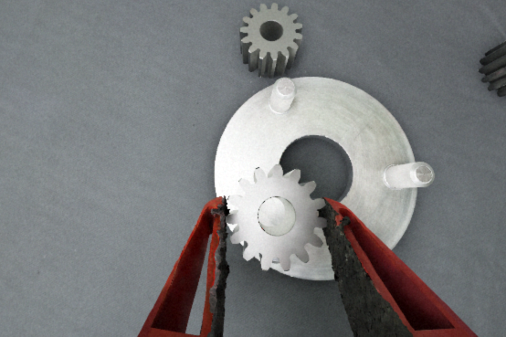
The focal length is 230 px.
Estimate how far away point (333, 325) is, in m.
0.15
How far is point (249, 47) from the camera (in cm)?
15.6
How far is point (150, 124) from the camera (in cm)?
16.7
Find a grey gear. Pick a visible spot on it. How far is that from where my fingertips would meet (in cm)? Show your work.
Where the fingertips would meet: pixel (273, 210), depth ≈ 10.4 cm
Grey gear: pixel (299, 214), depth ≈ 9.3 cm
Ahead = object depth − fingertip depth = 9.3 − 10.4 = -1.1 cm
Right of the fingertips ≈ 0.9 cm
Down from the fingertips ≈ -0.1 cm
Straight-line distance = √(ahead² + right² + down²) = √((-1.1)² + 0.9² + (-0.1)²) = 1.4 cm
